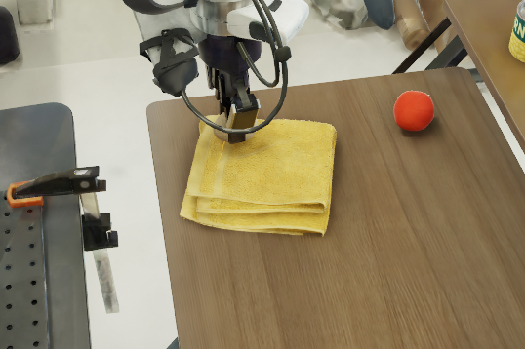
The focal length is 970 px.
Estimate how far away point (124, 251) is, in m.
2.029
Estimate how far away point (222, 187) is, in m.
1.155
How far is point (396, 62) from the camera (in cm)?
246.8
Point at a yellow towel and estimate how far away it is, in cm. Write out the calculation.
Pixel: (277, 197)
Endpoints: (191, 168), (331, 180)
Span in the image = √((331 − 191)² + (180 − 168)²) = 141 px
Physical span ≈ 17.0 cm
Depth = focal length × physical span ÷ span in the image = 970 × 17.0 ÷ 141 = 117.0 cm
